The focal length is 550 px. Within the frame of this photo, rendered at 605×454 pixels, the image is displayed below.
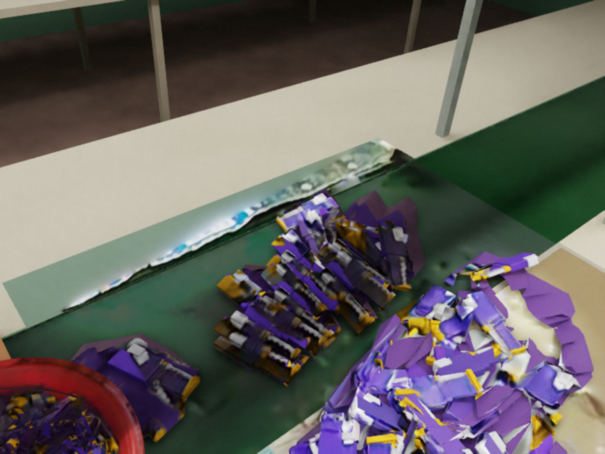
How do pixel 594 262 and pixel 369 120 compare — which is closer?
pixel 594 262

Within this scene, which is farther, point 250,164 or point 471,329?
point 250,164

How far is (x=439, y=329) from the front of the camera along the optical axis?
2.833 ft

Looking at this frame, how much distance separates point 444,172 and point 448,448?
0.780m

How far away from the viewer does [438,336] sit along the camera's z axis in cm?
85.2

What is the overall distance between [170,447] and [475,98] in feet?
4.234

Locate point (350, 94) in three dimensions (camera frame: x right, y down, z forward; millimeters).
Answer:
(138, -376, 1564)

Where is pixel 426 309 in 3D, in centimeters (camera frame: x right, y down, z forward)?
(20.3, 13.4, 89.6)

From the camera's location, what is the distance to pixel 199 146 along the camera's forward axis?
50.73 inches

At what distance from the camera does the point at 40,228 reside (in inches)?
40.32

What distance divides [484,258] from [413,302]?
0.605 feet

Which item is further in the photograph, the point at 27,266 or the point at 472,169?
the point at 472,169

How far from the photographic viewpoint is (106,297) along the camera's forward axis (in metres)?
0.905

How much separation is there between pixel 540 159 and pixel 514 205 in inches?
9.33

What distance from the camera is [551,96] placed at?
5.378ft

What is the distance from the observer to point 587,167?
1.334m

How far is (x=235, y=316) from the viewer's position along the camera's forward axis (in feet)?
2.777
